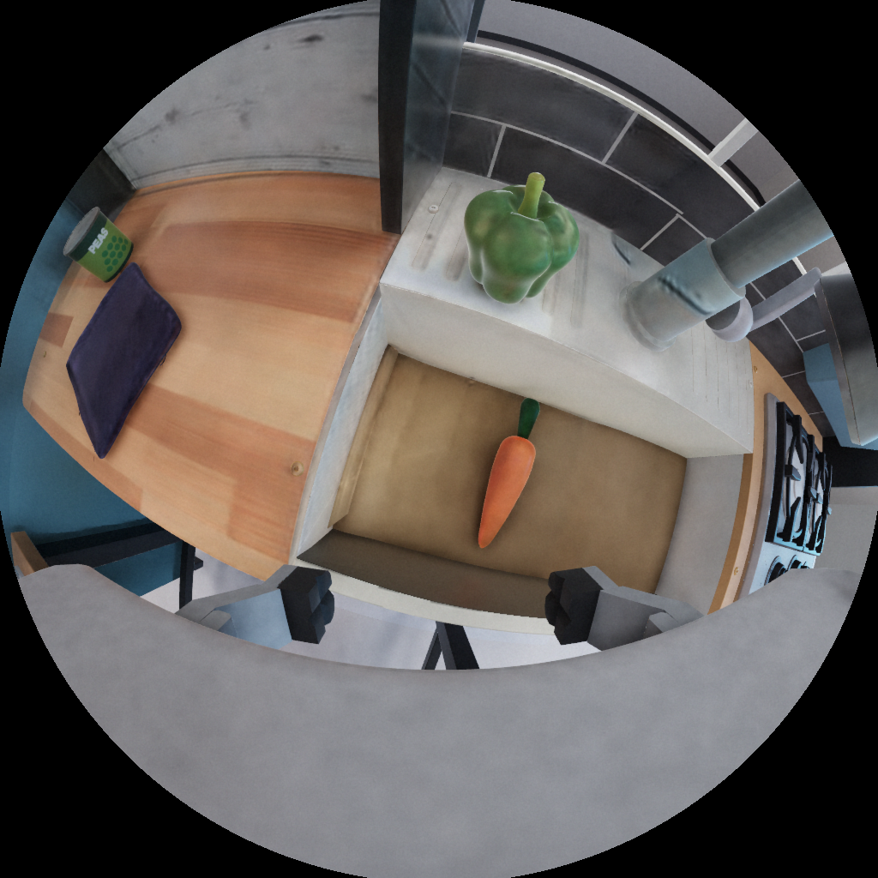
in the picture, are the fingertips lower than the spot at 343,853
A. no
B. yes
A

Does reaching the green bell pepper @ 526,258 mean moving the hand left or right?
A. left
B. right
B

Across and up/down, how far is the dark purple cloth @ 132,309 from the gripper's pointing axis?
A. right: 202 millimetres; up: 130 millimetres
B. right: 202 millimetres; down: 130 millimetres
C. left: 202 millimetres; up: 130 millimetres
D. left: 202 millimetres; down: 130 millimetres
C

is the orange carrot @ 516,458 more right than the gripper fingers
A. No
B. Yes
B

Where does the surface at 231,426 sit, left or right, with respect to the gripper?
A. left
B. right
A

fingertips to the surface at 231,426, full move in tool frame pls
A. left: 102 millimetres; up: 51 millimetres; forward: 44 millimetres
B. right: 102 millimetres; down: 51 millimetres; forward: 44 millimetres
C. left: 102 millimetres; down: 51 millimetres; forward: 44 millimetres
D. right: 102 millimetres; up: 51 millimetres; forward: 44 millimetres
A

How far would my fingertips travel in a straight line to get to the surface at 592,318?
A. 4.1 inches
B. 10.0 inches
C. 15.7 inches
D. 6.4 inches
D

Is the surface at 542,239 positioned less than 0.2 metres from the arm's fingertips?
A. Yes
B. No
A

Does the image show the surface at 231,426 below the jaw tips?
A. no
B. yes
A

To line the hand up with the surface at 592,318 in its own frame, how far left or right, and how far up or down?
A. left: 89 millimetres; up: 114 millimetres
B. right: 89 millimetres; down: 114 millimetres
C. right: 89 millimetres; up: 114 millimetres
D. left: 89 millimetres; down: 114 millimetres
C

